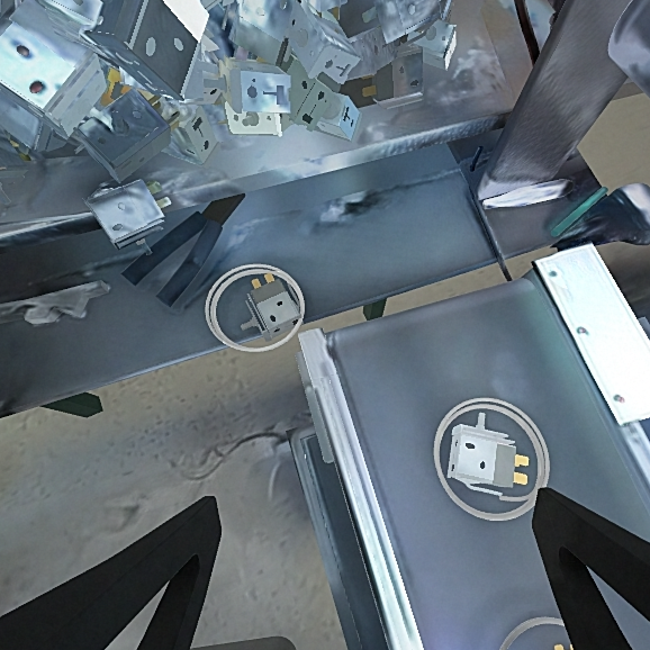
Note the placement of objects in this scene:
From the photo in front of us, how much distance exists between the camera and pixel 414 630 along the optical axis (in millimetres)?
237

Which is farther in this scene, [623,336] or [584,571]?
[623,336]

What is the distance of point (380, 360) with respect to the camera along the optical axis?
0.31 metres

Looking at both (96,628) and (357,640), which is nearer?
(96,628)

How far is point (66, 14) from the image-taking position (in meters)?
0.18

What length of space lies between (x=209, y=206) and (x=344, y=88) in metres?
0.17

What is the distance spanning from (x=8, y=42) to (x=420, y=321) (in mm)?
285

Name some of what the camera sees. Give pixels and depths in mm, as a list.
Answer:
- boxy electrical component (479,456): 259 mm

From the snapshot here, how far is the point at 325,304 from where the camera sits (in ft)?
1.23

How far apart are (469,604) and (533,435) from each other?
12.6 cm

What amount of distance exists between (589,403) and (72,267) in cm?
47.9

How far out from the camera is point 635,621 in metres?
0.23

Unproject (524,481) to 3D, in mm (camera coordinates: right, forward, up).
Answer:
(143, 254, -112)

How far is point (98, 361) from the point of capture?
0.36 meters

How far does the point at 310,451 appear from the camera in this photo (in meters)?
0.54

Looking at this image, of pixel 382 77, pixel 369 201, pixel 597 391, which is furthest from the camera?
pixel 369 201

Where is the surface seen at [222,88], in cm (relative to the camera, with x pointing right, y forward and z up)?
(-6.3, 26.8, 14.9)

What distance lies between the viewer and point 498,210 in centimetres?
40.8
